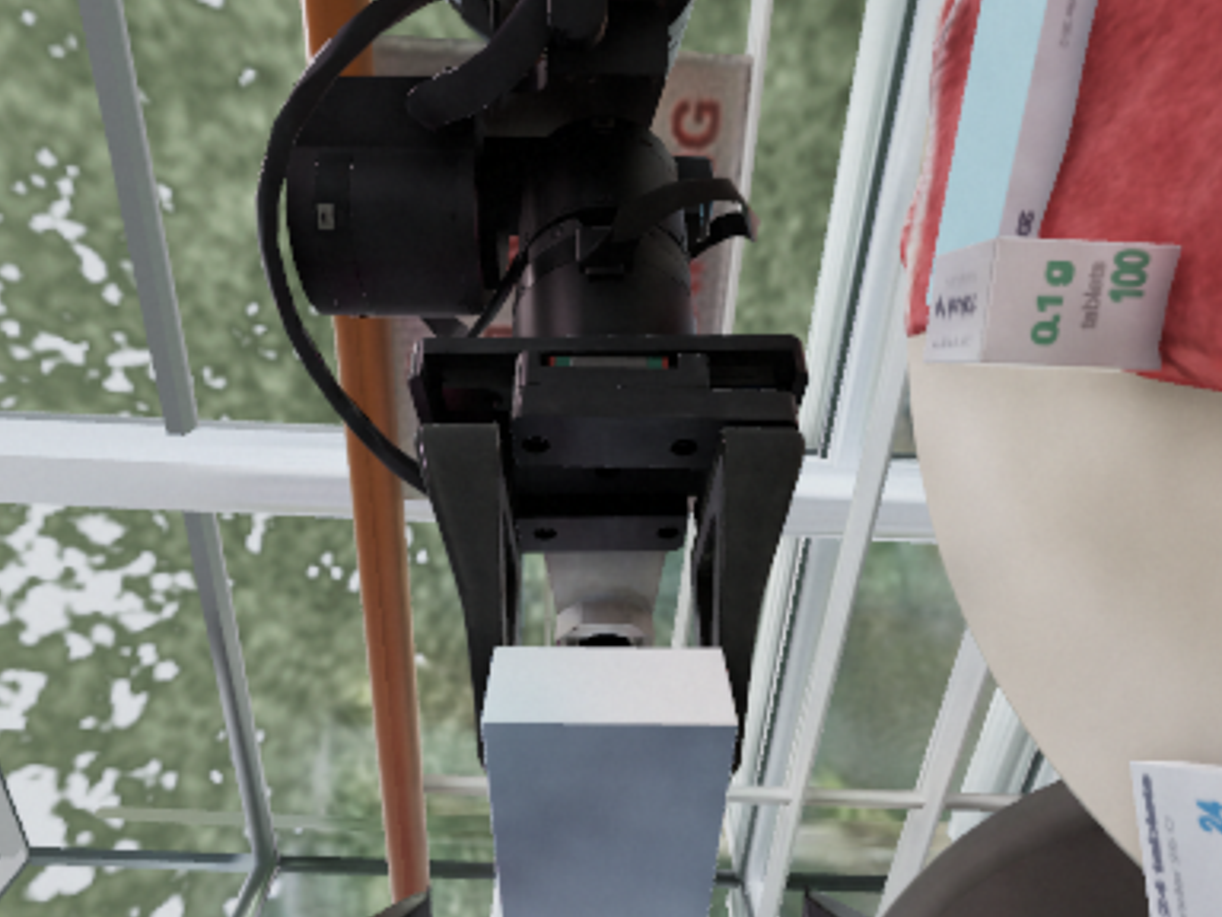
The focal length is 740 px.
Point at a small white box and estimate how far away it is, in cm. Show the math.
Location: (1039, 313)
Endpoints: (1048, 369), (1054, 239)
Span in the image = √((1054 − 1048)² + (369 − 239)²) = 130 px
Actual span ≈ 4.3 cm
Depth = focal length × actual span ÷ span in the image = 740 × 4.3 ÷ 130 = 24.5 cm
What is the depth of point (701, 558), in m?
0.200
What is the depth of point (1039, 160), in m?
0.328
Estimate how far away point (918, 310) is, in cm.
44.3
